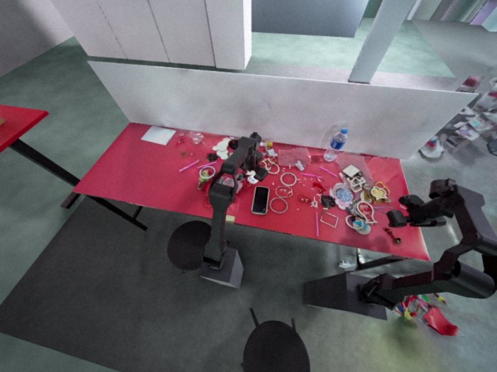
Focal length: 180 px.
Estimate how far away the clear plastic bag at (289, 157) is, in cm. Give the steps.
Physical size ≈ 19.4 cm
Opposite edges: (278, 159), (310, 156)
Size in the image = sqrt((310 - 278)^2 + (159 - 156)^2) = 32 px
Distance from the camera = focal length * physical size / size in the image = 180 * 19.4 / 32 = 109.1 cm
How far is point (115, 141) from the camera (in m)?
1.20
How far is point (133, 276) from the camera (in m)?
1.41
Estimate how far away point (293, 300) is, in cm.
130.8
